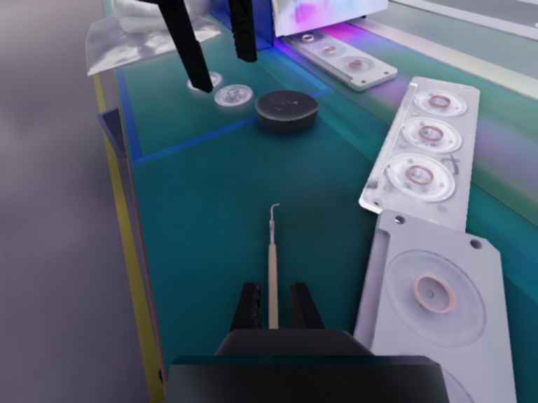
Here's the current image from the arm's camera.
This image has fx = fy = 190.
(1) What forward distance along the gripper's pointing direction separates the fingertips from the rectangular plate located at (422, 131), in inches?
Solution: 4 inches.
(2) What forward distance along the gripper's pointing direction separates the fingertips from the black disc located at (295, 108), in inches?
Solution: 4 inches.
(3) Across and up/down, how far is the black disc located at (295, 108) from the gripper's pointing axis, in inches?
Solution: Right 1 inch, up 6 inches.
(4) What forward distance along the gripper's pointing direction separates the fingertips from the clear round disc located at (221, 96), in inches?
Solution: 7 inches.
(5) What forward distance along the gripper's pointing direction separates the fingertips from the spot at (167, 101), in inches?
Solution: 7 inches.
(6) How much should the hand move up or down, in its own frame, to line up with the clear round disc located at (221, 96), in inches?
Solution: You'd move 8 inches up.
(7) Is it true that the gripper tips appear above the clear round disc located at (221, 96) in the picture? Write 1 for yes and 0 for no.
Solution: 0.
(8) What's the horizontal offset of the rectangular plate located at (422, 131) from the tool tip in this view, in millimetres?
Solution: Right 159 millimetres.
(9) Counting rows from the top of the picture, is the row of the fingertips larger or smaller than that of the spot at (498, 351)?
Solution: The row number is smaller for the fingertips.
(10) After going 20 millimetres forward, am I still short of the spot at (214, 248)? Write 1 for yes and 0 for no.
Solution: 1
